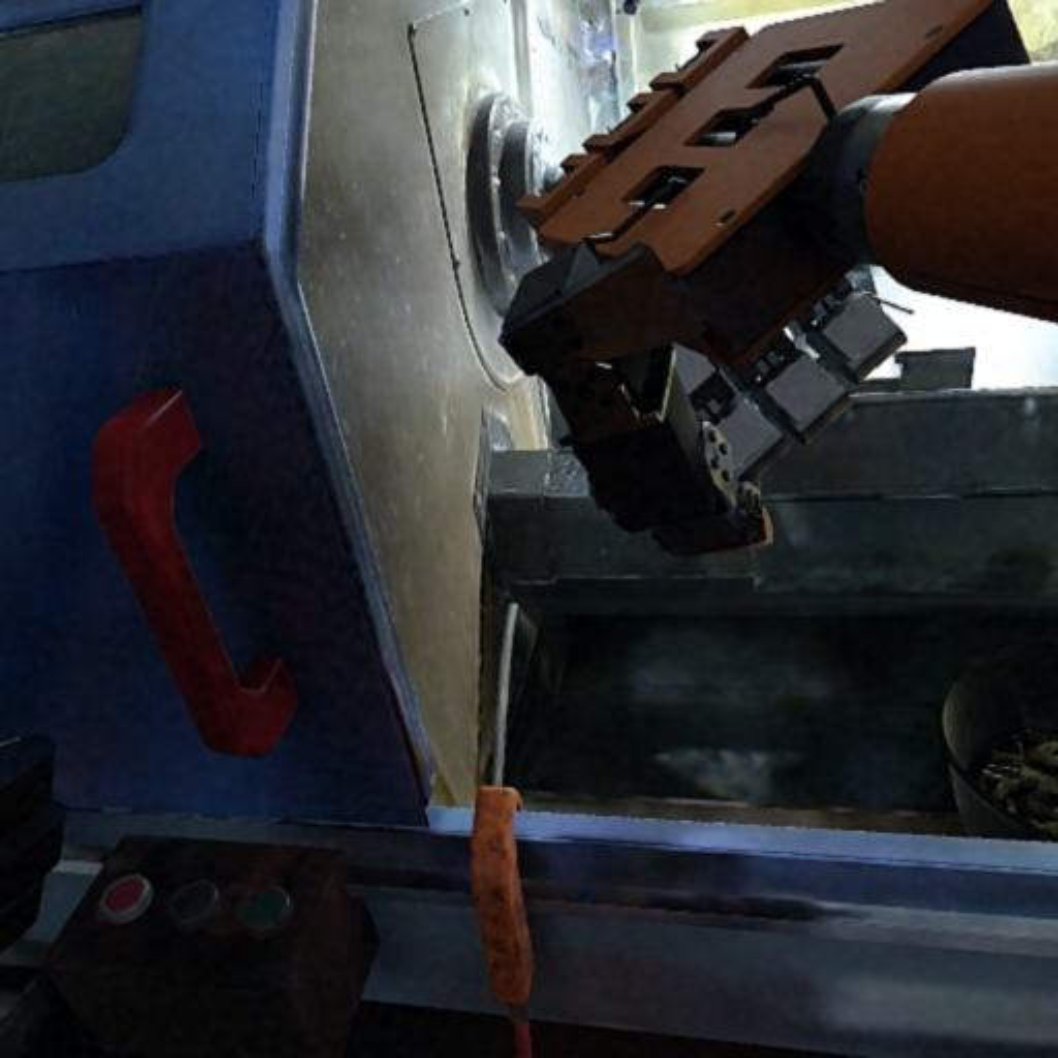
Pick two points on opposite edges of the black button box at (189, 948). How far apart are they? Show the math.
Physical span ≈ 18.9 cm
Edges: (55, 939), (373, 962)
Span in pixels = √((373 − 55)² + (962 − 939)²) = 319 px
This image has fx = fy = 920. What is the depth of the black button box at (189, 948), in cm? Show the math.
Depth = focal length × physical span ÷ span in pixels = 920 × 18.9 ÷ 319 = 54.5 cm
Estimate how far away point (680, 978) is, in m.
0.577
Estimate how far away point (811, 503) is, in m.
0.744
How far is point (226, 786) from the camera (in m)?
0.556
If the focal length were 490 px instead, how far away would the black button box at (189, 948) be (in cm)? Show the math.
Depth = focal length × physical span ÷ span in pixels = 490 × 18.9 ÷ 319 = 29.0 cm
